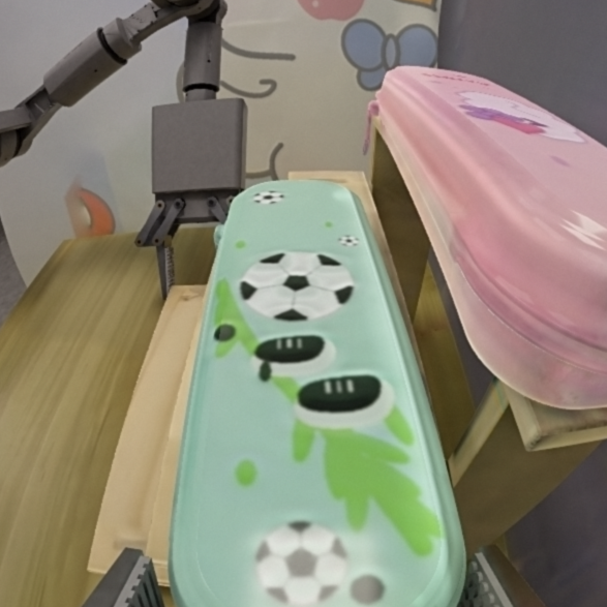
1. How do the mint green pencil case at <316, 445> and the pink pencil case at <562, 281> compare, which is closer to the camera?
The pink pencil case
2. Distance of pixel <231, 368> from camera < 20 centimetres?
Yes
3. How much depth separates pixel <475, 144> from pixel <416, 67>? Report lengths in cm.
10.8 centimetres
4. What depth does the camera see pixel <356, 394> at? Report lengths in cm.
10.4 centimetres
